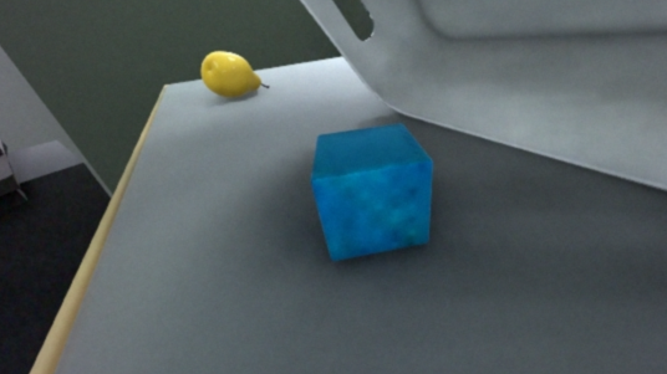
Set the gripper width for the blue cube: how wide is it?
A) 0.022 metres
B) 0.040 metres
B) 0.040 metres
Hey, which is nearer the camera, the blue cube or the yellow pear?
A) the yellow pear
B) the blue cube
B) the blue cube
